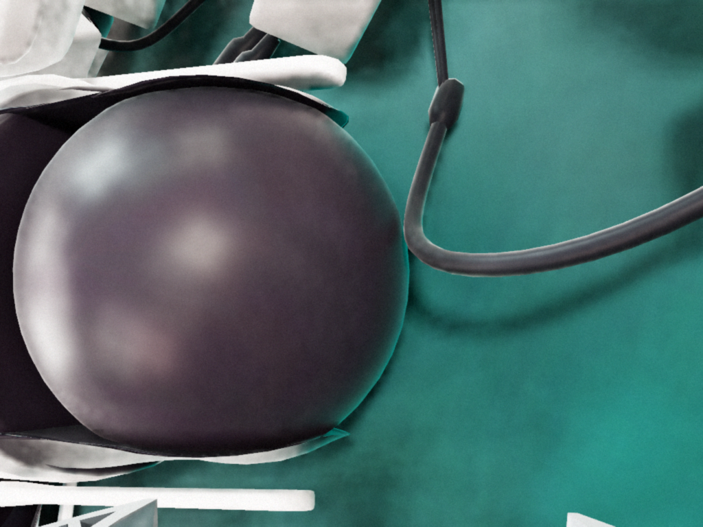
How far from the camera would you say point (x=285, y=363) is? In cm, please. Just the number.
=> 16.8
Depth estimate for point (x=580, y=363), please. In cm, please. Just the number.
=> 18.8
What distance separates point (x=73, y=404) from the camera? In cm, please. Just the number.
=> 18.0
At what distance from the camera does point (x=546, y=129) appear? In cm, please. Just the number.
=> 21.2
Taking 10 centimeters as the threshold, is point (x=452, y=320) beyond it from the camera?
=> yes
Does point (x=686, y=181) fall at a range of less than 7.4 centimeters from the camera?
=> no
